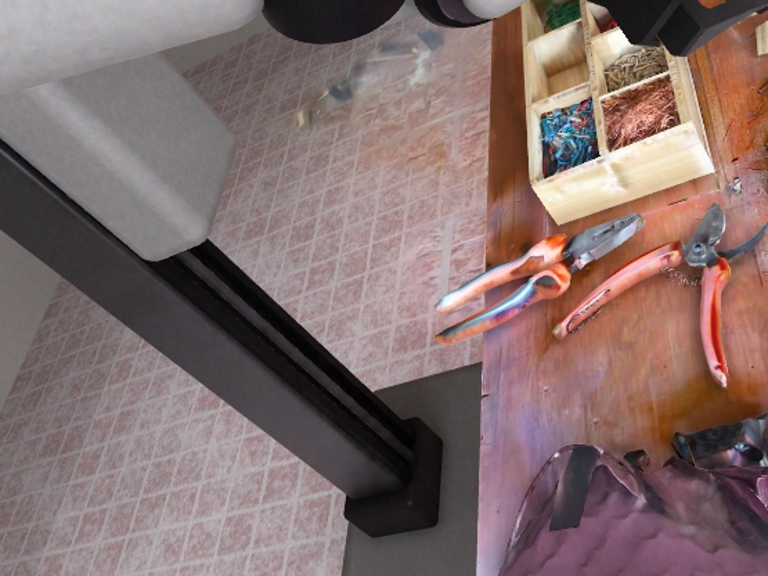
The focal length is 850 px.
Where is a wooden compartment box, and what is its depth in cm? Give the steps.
Location: (675, 157)
Edge pixels: (525, 117), (687, 73)
Size in pixels = √((687 - 525)² + (117 - 73)²) = 168 px
Actual size ≈ 14.1 cm
Distance from the camera = focal length · actual size / size in pixels = 850 · 14.1 / 168 = 71.3 cm
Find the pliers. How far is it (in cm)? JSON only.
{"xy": [543, 259], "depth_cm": 70.4}
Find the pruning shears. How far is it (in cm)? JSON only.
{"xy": [703, 258], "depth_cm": 63.0}
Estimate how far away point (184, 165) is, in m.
0.84
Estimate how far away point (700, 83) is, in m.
0.76
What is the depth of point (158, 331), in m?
1.03
